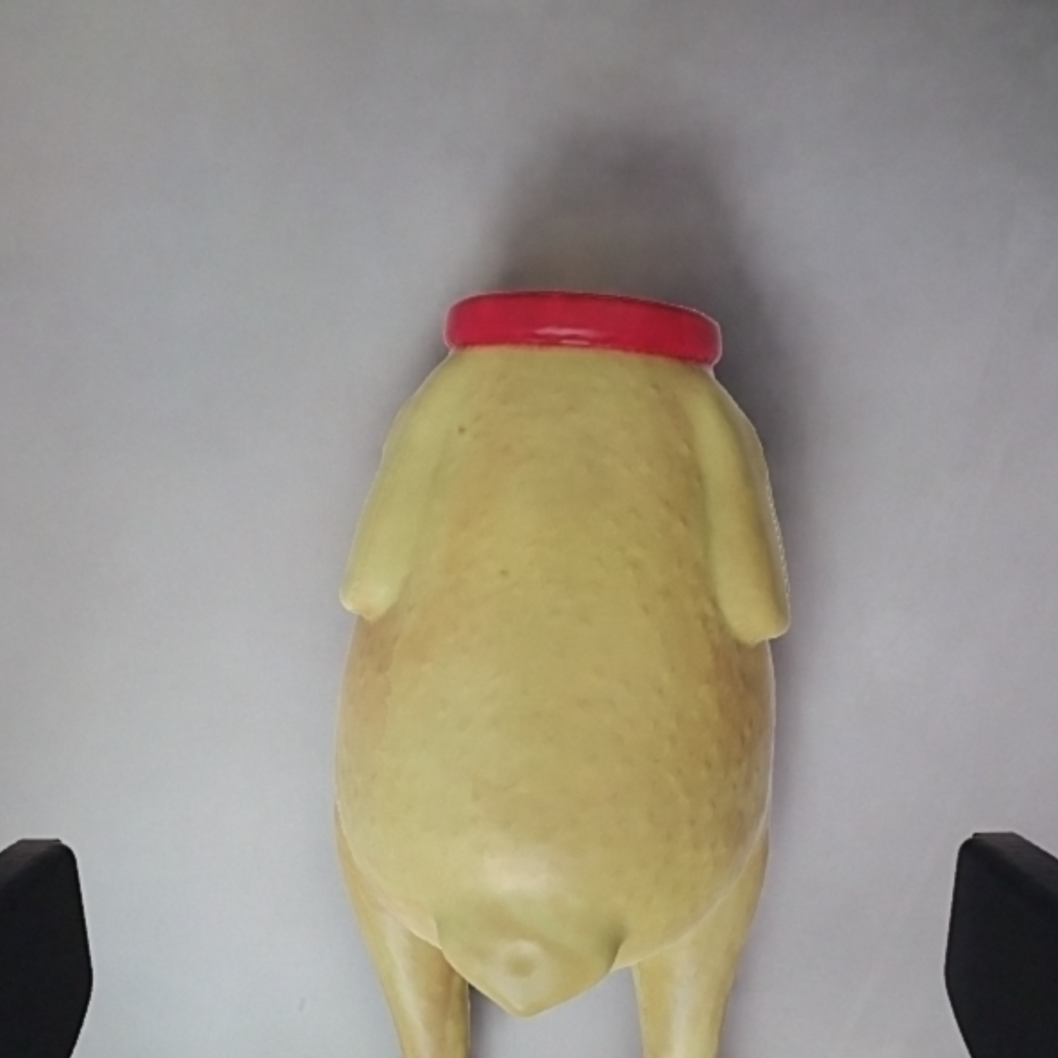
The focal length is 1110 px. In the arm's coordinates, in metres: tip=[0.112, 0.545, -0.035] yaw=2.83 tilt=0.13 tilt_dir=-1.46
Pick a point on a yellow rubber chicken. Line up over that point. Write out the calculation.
Yellow rubber chicken: at (556, 640)
Spot straight below the gripper: (534, 745)
Offset right in the image ≈ 0.003 m
Offset up in the image ≈ 0.016 m
Image right, in the arm's axes = (cos(yaw), sin(yaw)) = (cos(2.83), sin(2.83)) = (-0.952, 0.307)
Image up, in the arm's axes = (-sin(yaw), cos(yaw)) = (-0.307, -0.952)
Move = offset right × image right + offset up × image up = 0.003 × (-0.952, 0.307) + 0.016 × (-0.307, -0.952) = (-0.008, -0.014) m
New position = tip + move = (0.112, 0.545) + (-0.008, -0.014) = (0.104, 0.531) m
Distance to move = √((-0.008)² + (-0.014)²) = 0.016 m
Already lined up (within 0.02 m)? 0.016 < 0.02, so yes
